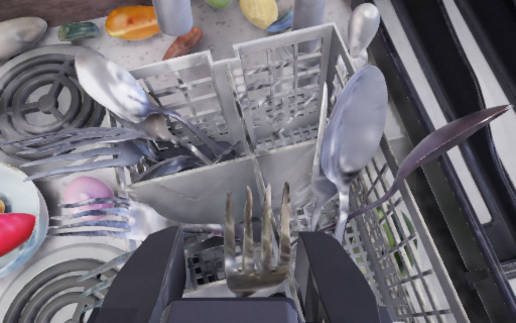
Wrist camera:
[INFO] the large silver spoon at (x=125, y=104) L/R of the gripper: Left.
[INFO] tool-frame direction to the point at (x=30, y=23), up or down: Up.
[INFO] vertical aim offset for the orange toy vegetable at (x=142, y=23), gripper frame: Up: 65 millimeters.
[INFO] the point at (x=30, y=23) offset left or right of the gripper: Left: 196 millimeters.
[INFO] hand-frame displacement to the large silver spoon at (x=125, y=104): Left: 67 millimeters / up: 37 millimeters / forward: 89 millimeters.
